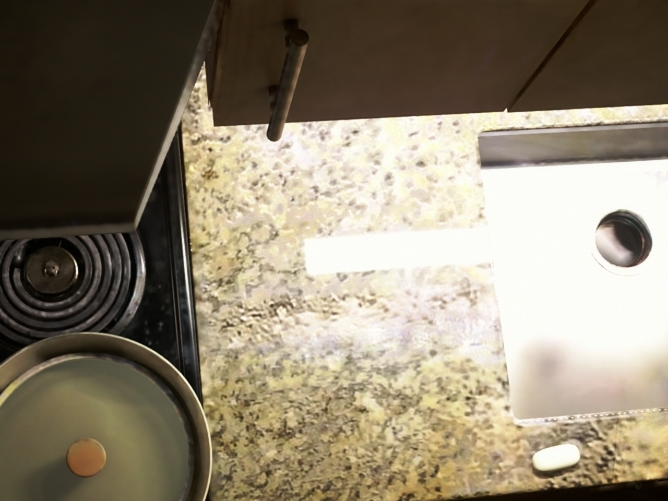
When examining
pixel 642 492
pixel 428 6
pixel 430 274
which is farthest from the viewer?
pixel 642 492

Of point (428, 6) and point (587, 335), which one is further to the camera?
point (587, 335)

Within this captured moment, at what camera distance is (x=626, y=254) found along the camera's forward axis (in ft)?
6.426

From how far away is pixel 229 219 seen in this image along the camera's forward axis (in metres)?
1.686

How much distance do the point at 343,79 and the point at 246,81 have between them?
0.076 m

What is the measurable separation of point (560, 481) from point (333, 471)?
0.291 m

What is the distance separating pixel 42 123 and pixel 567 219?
122.0 centimetres

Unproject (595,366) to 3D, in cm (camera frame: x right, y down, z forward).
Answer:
(36.9, 16.4, 184.8)

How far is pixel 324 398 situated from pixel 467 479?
20.8 cm

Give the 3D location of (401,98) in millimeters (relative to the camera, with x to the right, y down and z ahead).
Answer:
(55, -125, 1075)

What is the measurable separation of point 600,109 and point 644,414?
1.368ft

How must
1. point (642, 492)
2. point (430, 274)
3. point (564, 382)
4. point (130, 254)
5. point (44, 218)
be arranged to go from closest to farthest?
1. point (44, 218)
2. point (130, 254)
3. point (430, 274)
4. point (564, 382)
5. point (642, 492)

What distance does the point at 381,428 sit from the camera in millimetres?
1649

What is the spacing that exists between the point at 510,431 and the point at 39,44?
1.038 m

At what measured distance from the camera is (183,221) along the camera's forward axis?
5.274 feet

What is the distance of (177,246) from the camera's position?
159.8 cm

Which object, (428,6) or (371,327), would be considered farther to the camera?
(371,327)

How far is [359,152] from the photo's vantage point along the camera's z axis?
1730 millimetres

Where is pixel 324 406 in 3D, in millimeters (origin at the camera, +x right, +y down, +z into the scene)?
(-12, 197, 1646)

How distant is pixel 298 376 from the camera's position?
1650 mm

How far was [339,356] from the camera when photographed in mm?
1663

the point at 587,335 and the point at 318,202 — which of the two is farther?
the point at 587,335

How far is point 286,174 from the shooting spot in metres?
1.710
